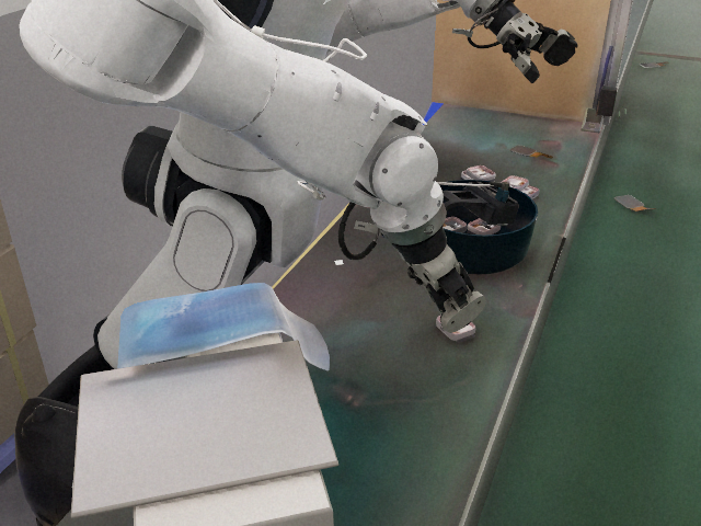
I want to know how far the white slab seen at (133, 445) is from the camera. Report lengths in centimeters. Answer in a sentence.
In camera coordinates, the white slab seen at (133, 445) has a depth of 56.2 centimetres.
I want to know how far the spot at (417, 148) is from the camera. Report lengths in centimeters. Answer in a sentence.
In camera coordinates, the spot at (417, 148) has a depth of 72.3 centimetres.
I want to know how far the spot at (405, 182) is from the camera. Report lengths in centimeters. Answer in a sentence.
In camera coordinates, the spot at (405, 182) has a depth of 73.0 centimetres.
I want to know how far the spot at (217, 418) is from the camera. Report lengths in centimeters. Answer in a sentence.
In camera coordinates, the spot at (217, 418) has a depth of 58.7 centimetres.
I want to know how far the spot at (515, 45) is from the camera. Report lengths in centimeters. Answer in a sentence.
In camera coordinates, the spot at (515, 45) has a depth of 129.2 centimetres.
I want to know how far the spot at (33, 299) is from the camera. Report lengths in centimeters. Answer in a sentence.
In camera coordinates, the spot at (33, 299) has a depth of 242.4 centimetres.
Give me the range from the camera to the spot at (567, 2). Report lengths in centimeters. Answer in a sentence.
By my estimate, the spot at (567, 2) is 145.6 centimetres from the camera.
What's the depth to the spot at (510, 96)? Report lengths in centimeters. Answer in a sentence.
From the lens, the spot at (510, 96) is about 159.2 centimetres away.
